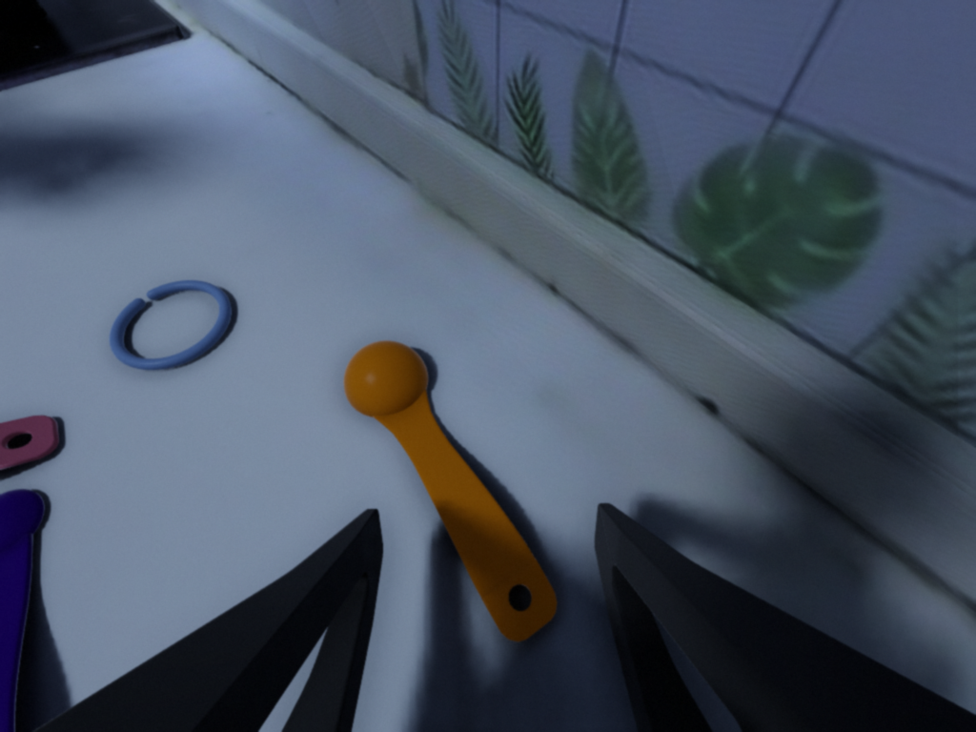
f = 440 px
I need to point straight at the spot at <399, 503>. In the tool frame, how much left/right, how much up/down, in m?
left 0.028, then down 0.013
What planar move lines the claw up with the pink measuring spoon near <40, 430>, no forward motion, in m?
left 0.152, then up 0.004
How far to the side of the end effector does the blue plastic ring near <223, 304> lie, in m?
left 0.106
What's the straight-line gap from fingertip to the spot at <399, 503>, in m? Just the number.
0.039
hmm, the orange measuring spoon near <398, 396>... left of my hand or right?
left
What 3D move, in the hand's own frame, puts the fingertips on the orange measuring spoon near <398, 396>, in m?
left 0.030, then up 0.014, then forward 0.047
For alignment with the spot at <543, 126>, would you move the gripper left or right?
right
